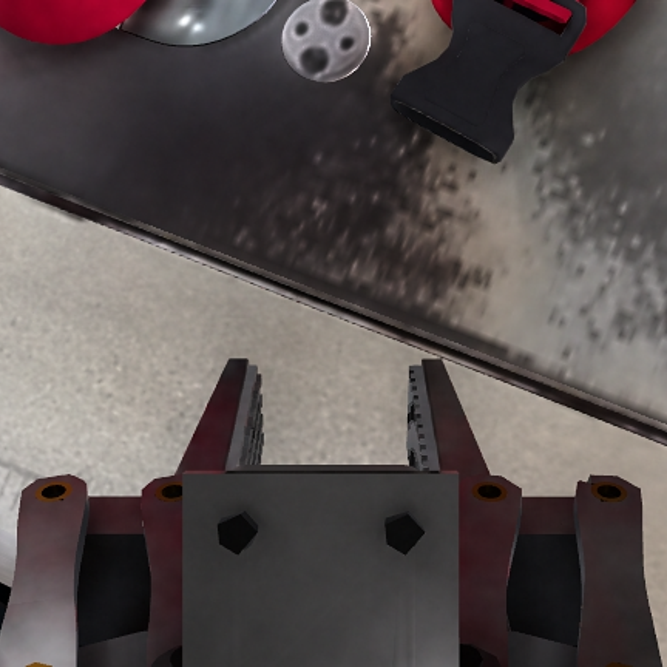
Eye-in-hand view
the spot at column 457, row 348 horizontal side vs hand: right
forward reach from the gripper tips to the spot at column 186, row 162 (inches): 3
the spot at column 457, row 348 depth value (inches): 10
